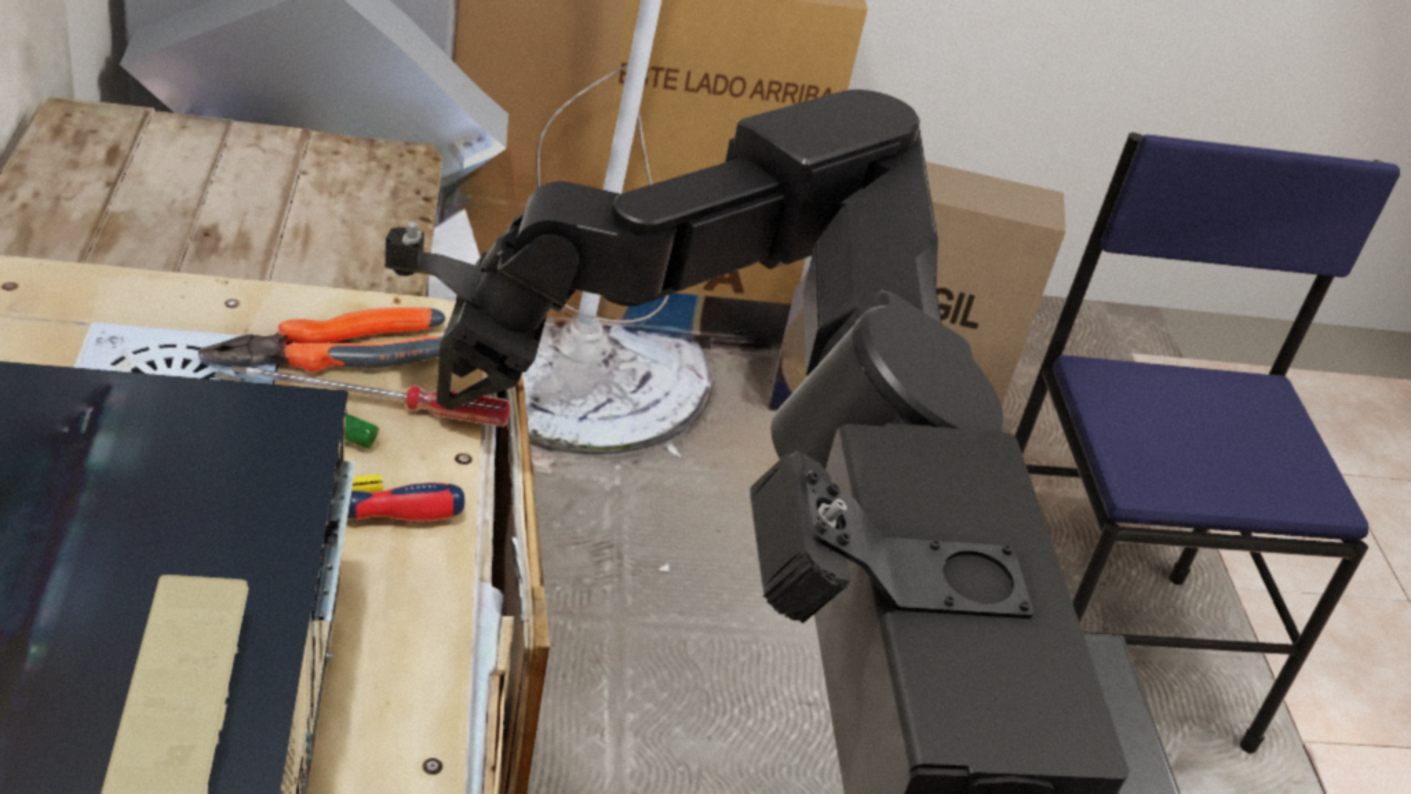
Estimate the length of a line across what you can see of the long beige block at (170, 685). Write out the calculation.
Physical size ≈ 4.8 cm
Edge pixels: (132, 677), (225, 698)
Size in pixels = √((225 - 132)² + (698 - 677)²) = 95 px
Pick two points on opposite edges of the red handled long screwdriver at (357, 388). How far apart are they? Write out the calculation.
Physical size ≈ 23.0 cm
Edge pixels: (228, 367), (509, 413)
Size in pixels = √((509 - 228)² + (413 - 367)²) = 285 px
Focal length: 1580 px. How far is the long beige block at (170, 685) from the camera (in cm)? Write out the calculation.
Distance = focal length · physical size / size in pixels = 1580 · 4.8 / 95 = 79.8 cm
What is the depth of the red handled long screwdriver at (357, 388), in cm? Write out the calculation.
Distance = focal length · physical size / size in pixels = 1580 · 23.0 / 285 = 127.5 cm
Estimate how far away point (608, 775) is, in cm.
225.0
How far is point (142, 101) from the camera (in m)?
2.492
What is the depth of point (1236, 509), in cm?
217.4
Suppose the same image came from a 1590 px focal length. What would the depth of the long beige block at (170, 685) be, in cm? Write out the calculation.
Distance = focal length · physical size / size in pixels = 1590 · 4.8 / 95 = 80.3 cm
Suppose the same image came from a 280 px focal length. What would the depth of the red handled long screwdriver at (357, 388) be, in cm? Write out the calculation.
Distance = focal length · physical size / size in pixels = 280 · 23.0 / 285 = 22.6 cm
